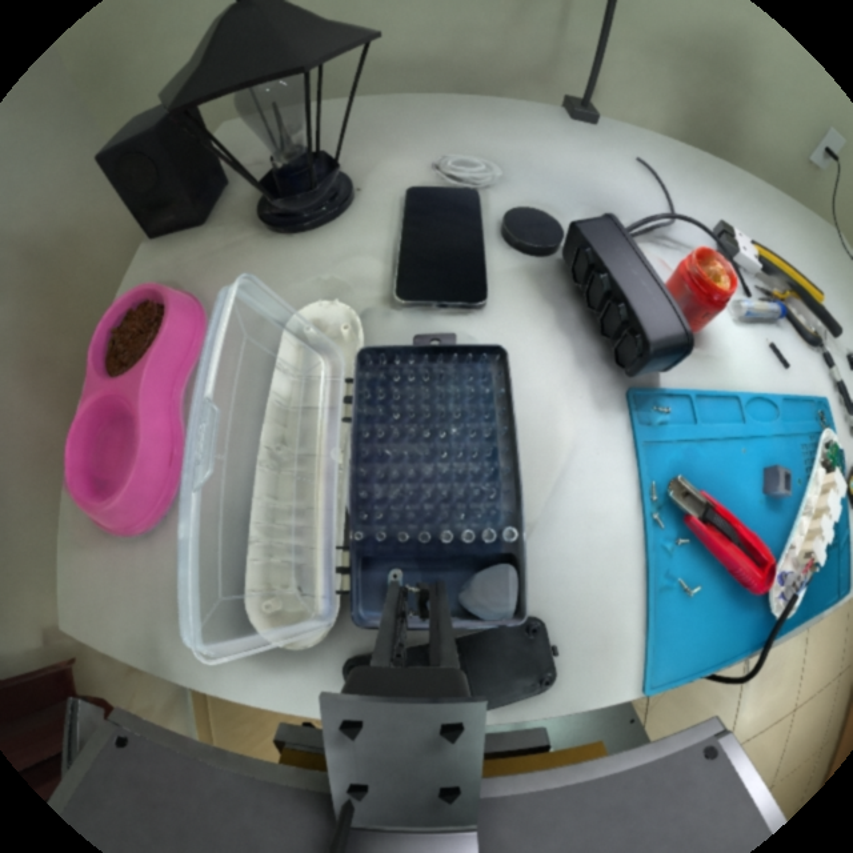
Give the straight-line distance between the black smartphone and the tool tip. [cm] A rough figure will do. Answer in JSON.
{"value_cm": 25}

Move the jaws to point at the pink double bowl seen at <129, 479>: how far each way? [cm] A rough figure will do. Answer in JSON. Use signs: + is right and down.
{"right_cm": -20, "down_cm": -3}

sideways + vertical offset from gripper axis to the black loudspeaker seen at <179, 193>
[cm] A rough figure will do. Answer in JSON. Count right and down as positive.
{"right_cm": -24, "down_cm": -28}

How far does the hand need to go straight ahead to be even with the clear lidded case seen at <416, 512>? [cm] A rough figure will do. Answer in JSON.
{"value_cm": 4}

